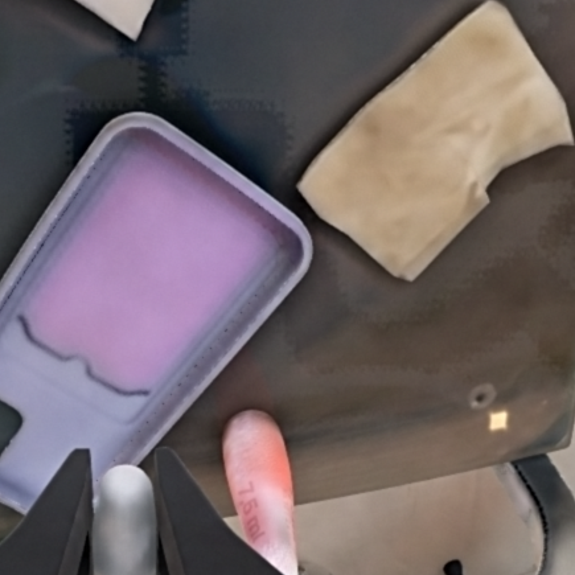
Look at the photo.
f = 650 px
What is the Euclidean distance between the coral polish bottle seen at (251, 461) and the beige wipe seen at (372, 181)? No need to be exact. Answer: 10 centimetres.
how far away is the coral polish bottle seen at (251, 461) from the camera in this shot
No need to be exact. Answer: 21 centimetres.
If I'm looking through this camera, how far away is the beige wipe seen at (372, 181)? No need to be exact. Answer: 21 centimetres.
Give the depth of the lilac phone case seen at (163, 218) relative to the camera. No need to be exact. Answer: 20 centimetres.
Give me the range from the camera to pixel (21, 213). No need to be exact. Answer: 20 centimetres.
